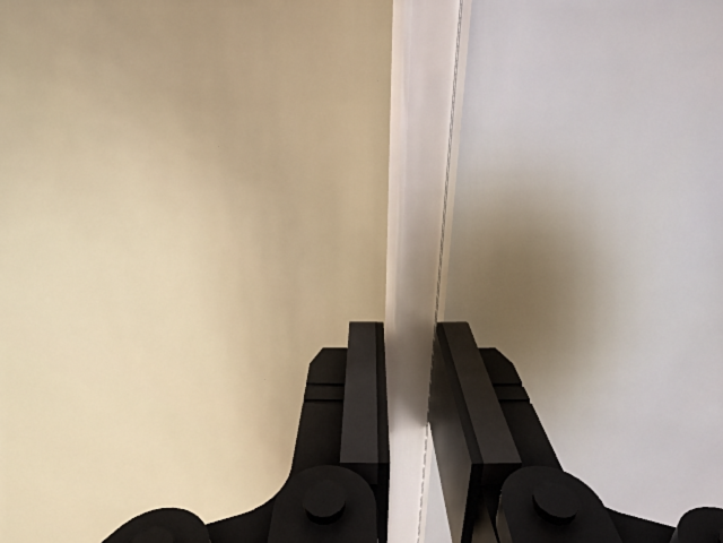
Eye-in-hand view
is the point at 546,252 more distant from the lens than the point at 660,455
a) No
b) Yes
a
In this picture, how far from the camera is the point at 132,259?
a) 0.08 m
b) 0.14 m
b
What's the camera's distance to the point at 7,289?
a) 0.19 m
b) 0.13 m
b
Where along the depth axis is the point at 266,49, counting from the camera?
a) 0.12 m
b) 0.06 m
c) 0.03 m
a
How far does the point at 105,502 lie from the point of view of this shot?
a) 0.12 m
b) 0.17 m
b
i need the depth for the point at 671,58
a) 0.11 m
b) 1.08 m
c) 0.23 m
d) 0.50 m
a
Next, the distance between the point at 546,252 and the point at 660,455.
a) 0.18 m
b) 0.07 m
c) 0.04 m
d) 0.11 m
d
